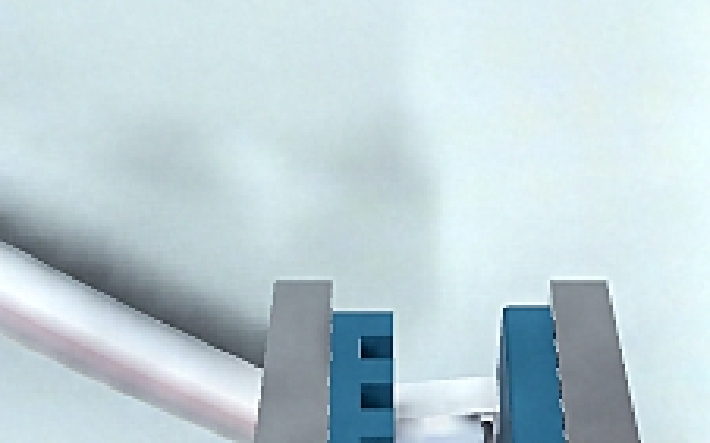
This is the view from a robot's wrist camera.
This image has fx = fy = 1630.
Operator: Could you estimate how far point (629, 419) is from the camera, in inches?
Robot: Roughly 4 inches.
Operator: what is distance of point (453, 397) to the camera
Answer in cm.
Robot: Roughly 10 centimeters.
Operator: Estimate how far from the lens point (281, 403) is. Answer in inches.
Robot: Roughly 4 inches.
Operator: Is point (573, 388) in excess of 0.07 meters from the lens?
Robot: Yes.
